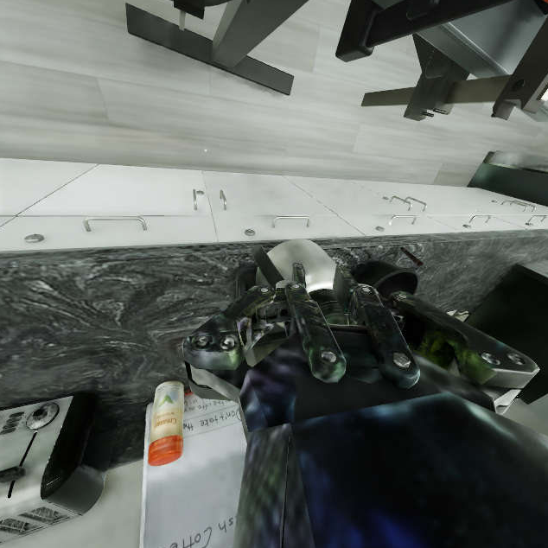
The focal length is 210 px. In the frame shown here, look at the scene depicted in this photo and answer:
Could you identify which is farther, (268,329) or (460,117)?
(460,117)

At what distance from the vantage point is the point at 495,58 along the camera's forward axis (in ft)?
0.604

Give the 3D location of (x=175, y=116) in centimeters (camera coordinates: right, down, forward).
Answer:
(-43.2, -69.5, 93.4)

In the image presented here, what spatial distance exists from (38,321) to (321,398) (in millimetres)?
540

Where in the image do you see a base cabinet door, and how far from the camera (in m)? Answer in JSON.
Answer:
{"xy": [128, 196], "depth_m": 0.613}

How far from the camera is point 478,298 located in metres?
0.936

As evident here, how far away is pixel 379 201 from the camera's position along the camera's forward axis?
2.976 ft

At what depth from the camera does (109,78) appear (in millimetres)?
812

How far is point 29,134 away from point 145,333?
102.3cm

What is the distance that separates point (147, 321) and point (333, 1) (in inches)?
54.99

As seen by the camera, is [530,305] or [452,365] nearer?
[452,365]

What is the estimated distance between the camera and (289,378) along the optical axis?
7.2 cm

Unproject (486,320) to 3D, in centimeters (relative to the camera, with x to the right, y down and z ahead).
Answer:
(95.1, 20.6, 94.6)

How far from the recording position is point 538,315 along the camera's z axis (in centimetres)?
79.6

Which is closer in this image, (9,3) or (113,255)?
(113,255)

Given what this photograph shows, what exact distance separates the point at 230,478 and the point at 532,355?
117.0 centimetres

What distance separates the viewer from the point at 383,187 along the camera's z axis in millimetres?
1168

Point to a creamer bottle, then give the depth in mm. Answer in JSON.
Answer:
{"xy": [168, 423], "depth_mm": 515}

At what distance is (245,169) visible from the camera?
1148 millimetres
